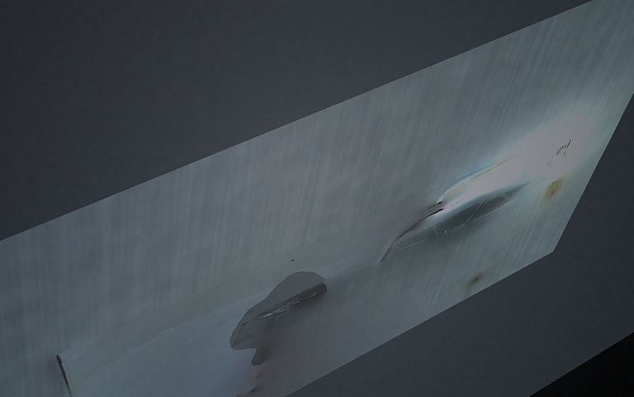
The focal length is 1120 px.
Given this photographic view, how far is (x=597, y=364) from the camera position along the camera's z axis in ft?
8.677

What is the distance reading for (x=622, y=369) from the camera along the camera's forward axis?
2.646 metres

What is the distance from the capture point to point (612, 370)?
2.639 m

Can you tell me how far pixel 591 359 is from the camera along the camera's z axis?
2652mm

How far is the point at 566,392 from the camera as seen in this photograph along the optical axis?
2582mm

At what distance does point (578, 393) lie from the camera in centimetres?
258.5

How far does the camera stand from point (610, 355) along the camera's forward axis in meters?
2.667

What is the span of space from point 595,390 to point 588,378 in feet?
0.113

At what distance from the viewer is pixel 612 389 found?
8.546 ft

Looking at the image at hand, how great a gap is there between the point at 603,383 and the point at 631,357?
11.3 cm

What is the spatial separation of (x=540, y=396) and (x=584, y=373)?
5.33 inches

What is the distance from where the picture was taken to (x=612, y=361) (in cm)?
265.6

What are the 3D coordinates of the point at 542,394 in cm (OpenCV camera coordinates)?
(51.8, 45.0, 256.9)

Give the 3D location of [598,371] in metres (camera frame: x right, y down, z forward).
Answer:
(0.661, 0.407, 2.632)

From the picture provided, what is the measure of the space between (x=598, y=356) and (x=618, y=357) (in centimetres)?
4.9

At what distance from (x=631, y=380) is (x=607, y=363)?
6.7 cm

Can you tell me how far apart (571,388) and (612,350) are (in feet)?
0.542

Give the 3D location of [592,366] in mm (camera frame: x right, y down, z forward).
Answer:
(649, 396, 2638)
